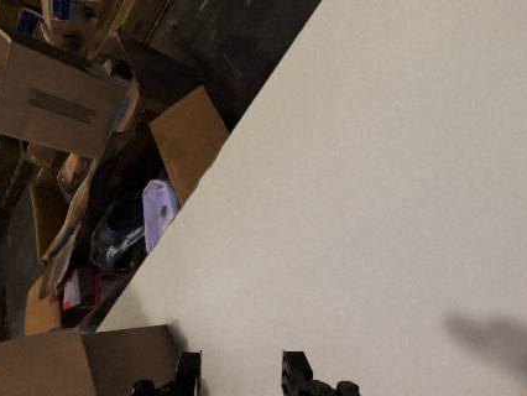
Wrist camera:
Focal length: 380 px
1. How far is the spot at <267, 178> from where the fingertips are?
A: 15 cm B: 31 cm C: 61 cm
B
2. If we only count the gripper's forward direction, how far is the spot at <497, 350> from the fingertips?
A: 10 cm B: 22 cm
A
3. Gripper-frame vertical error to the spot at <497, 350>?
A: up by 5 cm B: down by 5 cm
B
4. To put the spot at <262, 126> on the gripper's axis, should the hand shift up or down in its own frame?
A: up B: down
A
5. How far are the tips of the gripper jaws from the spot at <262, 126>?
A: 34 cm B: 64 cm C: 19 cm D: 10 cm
A
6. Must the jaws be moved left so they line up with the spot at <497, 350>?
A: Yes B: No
B
